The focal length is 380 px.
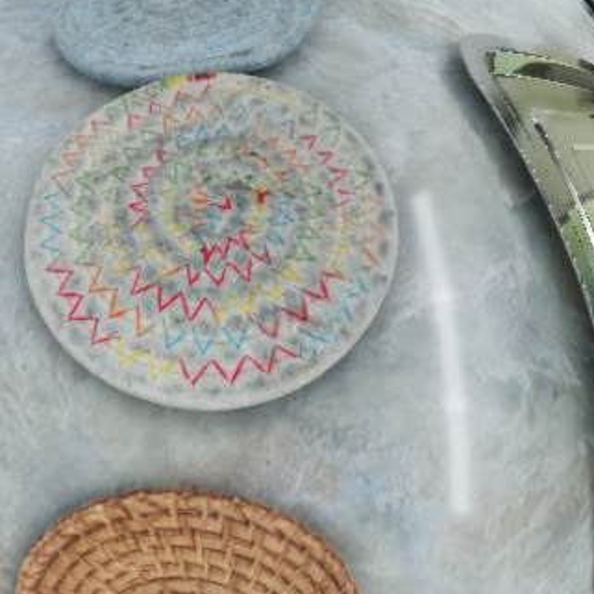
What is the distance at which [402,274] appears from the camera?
11.3cm

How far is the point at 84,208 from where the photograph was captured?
0.288 ft

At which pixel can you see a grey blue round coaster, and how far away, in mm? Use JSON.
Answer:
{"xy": [106, 39], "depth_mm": 103}

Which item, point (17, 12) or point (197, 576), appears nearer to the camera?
point (197, 576)

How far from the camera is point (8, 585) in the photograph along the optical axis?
6.4cm

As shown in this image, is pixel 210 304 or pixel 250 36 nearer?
pixel 210 304

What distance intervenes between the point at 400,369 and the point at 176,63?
12.2 cm

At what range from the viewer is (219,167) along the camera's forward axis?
0.100 m

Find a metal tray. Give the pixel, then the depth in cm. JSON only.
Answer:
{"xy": [581, 147], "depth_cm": 16.1}

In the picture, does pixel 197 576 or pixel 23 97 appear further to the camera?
pixel 23 97

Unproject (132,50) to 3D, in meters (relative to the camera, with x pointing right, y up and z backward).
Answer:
(-0.055, 0.089, -0.104)

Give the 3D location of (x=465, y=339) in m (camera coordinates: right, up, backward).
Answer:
(0.055, -0.013, -0.114)

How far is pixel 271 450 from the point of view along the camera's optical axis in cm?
9.3

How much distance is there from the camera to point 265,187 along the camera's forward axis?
101 millimetres

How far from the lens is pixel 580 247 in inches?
4.83

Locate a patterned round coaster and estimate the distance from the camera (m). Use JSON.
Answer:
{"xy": [245, 222], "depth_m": 0.097}

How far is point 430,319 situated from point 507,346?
35 mm

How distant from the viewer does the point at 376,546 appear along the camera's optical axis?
92 millimetres

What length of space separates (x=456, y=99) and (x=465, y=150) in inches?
1.18

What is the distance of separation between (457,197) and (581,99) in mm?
177
